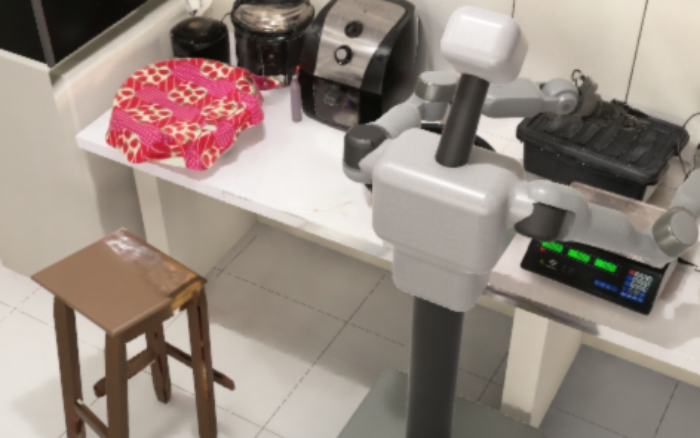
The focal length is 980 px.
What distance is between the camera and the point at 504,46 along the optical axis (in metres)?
1.875

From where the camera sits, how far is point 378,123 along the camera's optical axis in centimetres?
226.6

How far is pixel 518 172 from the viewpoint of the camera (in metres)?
2.099

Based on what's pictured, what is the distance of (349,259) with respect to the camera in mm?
3888

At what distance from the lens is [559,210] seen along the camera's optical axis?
2045mm

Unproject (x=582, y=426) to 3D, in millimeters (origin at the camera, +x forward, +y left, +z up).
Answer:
(3261, -770, -690)

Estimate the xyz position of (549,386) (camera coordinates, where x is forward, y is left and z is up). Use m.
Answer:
(3.183, -0.646, -0.544)

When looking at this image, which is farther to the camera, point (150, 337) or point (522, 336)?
point (150, 337)

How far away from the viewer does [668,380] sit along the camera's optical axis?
3.409 meters

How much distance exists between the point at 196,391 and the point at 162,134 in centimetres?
81.3

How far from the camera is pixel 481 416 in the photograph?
2.980 m

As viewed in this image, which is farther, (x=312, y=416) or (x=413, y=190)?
(x=312, y=416)

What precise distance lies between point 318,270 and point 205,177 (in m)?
1.062

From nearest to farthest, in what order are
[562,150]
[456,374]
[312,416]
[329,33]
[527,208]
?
[527,208] < [456,374] < [562,150] < [329,33] < [312,416]

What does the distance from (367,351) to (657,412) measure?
1009mm

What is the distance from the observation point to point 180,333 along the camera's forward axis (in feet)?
11.775

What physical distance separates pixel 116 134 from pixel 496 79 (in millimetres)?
1326
